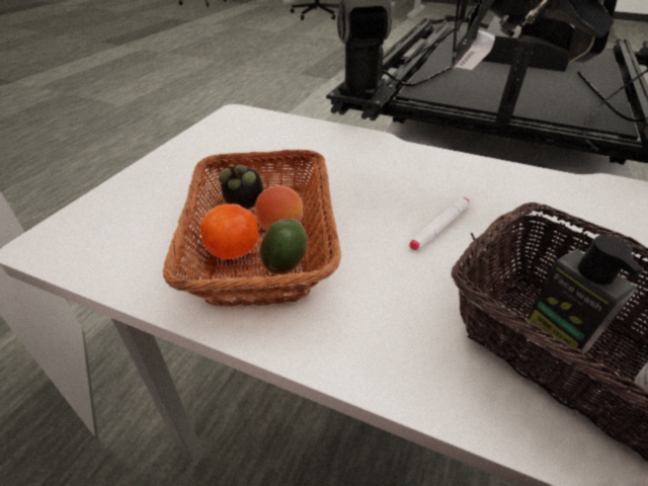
Question: Measure the straight-line distance from the orange mandarin @ column 223, row 234 to the dark grey pump bottle @ column 588, row 289. (Unit: mm) Digits only.
Answer: 390

Question: Measure the straight-line distance from point column 290, row 175 to the green lime @ column 280, row 238. (Unit: mm) Digits only.
Answer: 226

Question: Measure the straight-line distance from point column 495, row 204 to point column 336, row 449. (Unit: mm) Digits only.
Answer: 791

Question: Measure the straight-line distance from point column 207, row 463 to point column 542, row 172. (Unit: mm) Digits only.
Answer: 1046

Question: Measure the straight-line distance from point column 635, row 431 to point column 246, row 326. (Unit: mm) Digits only.
Answer: 382

Question: Has the dark grey pump bottle @ column 588, row 289 got more than 250 mm of space between it and the camera? True or false?
Answer: True

